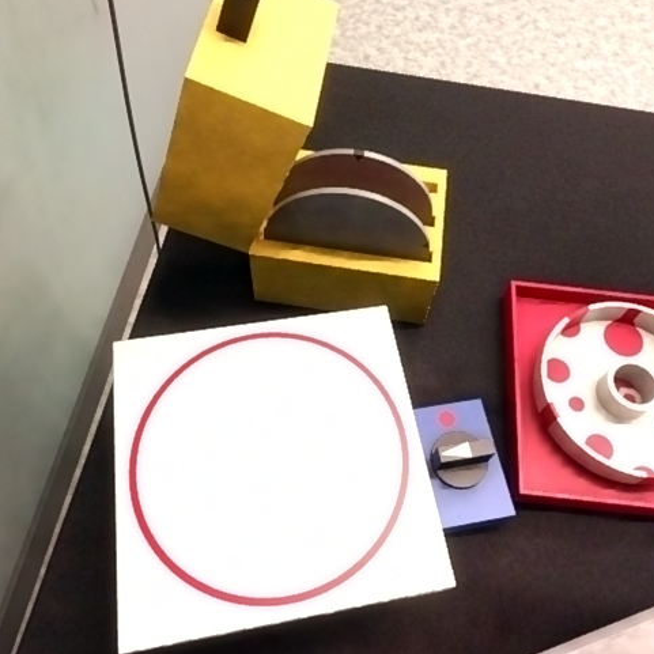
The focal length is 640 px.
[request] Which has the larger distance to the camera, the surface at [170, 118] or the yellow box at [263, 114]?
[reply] The surface at [170, 118]
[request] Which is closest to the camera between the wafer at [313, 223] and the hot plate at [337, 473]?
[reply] The hot plate
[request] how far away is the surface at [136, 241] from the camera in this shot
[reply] Around 128.8 cm
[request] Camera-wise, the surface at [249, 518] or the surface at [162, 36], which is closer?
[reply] The surface at [249, 518]
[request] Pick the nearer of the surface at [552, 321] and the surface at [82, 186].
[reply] The surface at [552, 321]
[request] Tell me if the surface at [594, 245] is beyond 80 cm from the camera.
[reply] No
